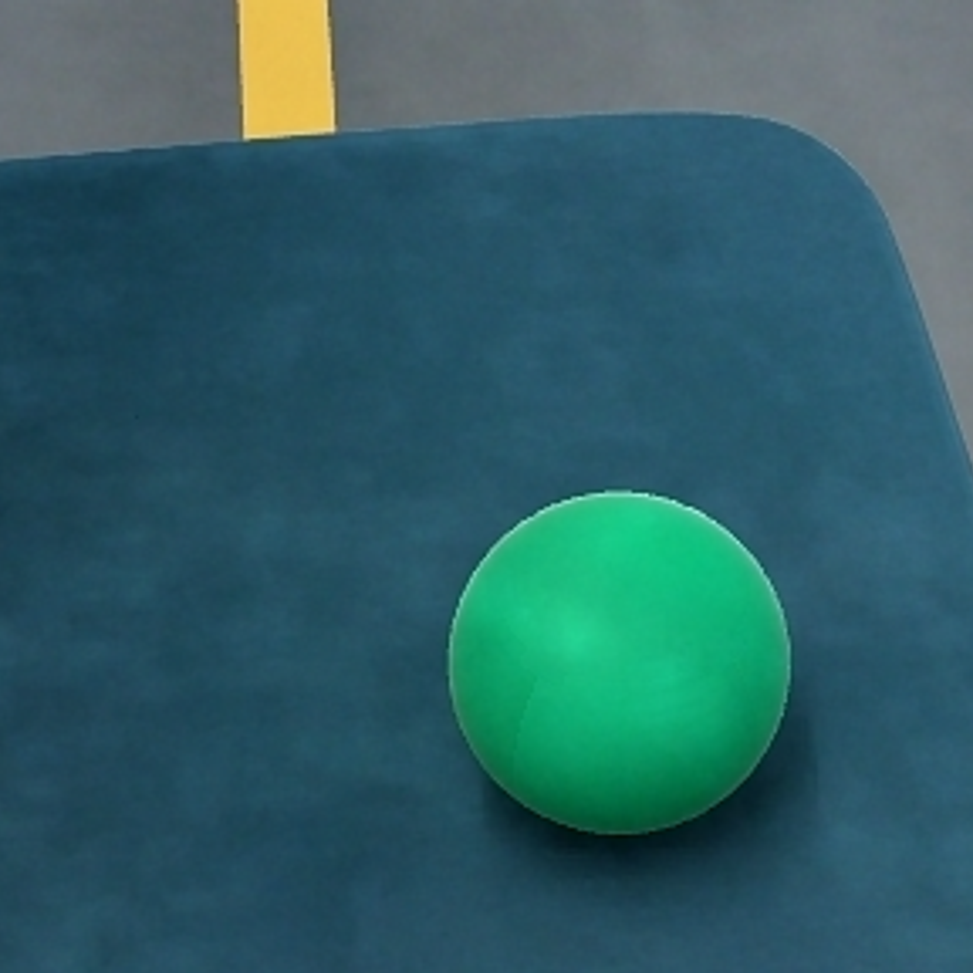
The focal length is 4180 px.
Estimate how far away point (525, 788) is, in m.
0.764
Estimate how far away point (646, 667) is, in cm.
74.7
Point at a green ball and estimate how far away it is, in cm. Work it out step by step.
Position in the image: (626, 707)
Edges: (449, 663), (790, 663)
Size in pixels = 790 − 449 = 341 px
Actual size ≈ 6.3 cm
Depth = focal length × actual size / size in pixels = 4180 × 6.3 / 341 = 77.2 cm
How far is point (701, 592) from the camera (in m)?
0.753
